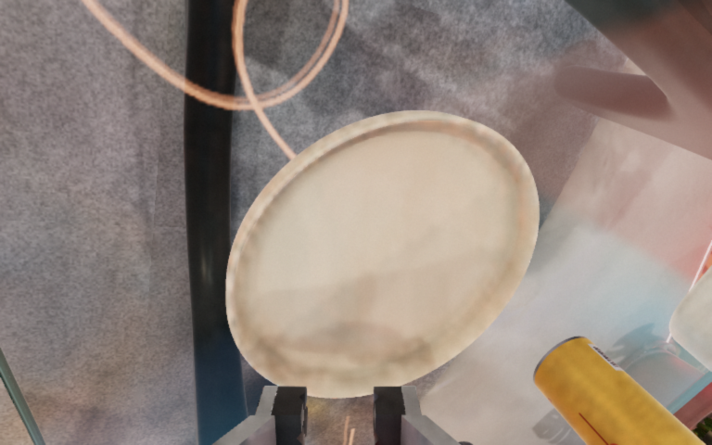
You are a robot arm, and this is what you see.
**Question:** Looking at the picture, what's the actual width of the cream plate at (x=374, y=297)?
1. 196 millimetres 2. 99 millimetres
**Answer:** 1

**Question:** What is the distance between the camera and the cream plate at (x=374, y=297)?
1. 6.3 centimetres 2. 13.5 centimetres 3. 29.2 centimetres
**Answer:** 3

